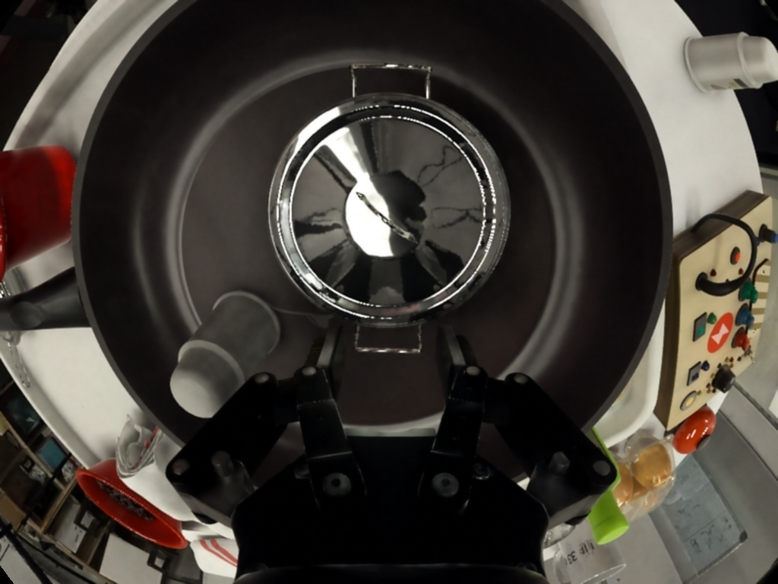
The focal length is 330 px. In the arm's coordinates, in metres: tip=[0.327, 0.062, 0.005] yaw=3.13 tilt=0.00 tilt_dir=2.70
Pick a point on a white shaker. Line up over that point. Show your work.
White shaker: at (697, 84)
Going straight down, the gripper lands at: (389, 320)
Error right in the picture ≈ 0.221 m
Error up in the picture ≈ 0.177 m
Picture right, in the arm's axes = (cos(yaw), sin(yaw)) = (cos(3.13), sin(3.13)) = (-1.000, 0.012)
Picture up, in the arm's axes = (-sin(yaw), cos(yaw)) = (-0.012, -1.000)
Move = error right × picture right + error up × picture up = 0.221 × (-1.000, 0.012) + 0.177 × (-0.012, -1.000) = (-0.223, -0.174) m
New position = tip + move = (0.327, 0.062) + (-0.223, -0.174) = (0.104, -0.112) m
Distance to move = √((-0.223)² + (-0.174)²) = 0.283 m
Lined up before the move (within 0.02 m)? 0.283 ≥ 0.02, so no
